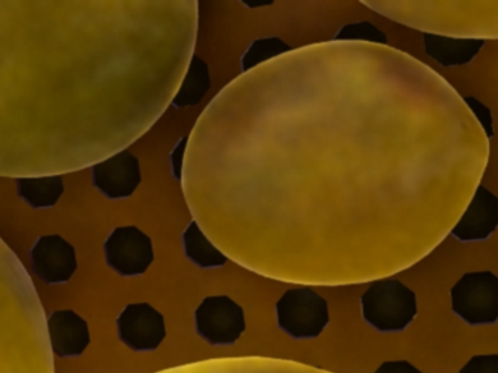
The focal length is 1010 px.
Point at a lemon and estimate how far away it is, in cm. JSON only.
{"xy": [310, 141], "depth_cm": 17.6}
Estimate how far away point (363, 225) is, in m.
0.18
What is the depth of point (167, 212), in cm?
23.4
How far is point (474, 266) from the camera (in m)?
0.22
